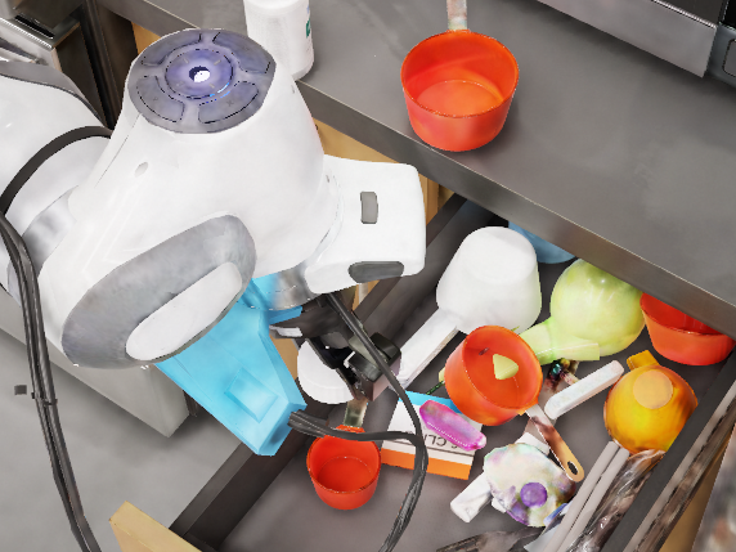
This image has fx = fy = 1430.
The distance from the camera to the white utensil at <552, 402> is 1.11 meters.
Of the red cup at <439, 72> and the spot at <286, 227>, the more distant from the viewpoint is the red cup at <439, 72>.
The direct distance between the red cup at <439, 72> and the spot at <84, 294> works out to 0.55 meters.
The distance from the camera to the spot at <538, 158> exceeds that to the spot at <274, 445> by 0.33 meters.
The spot at <84, 294> appears at a camera distance of 0.69 meters.
Measured from the camera, the white cup at <499, 263> is 1.16 meters away.
The spot at <324, 404> has a depth from the camera of 1.15 meters.
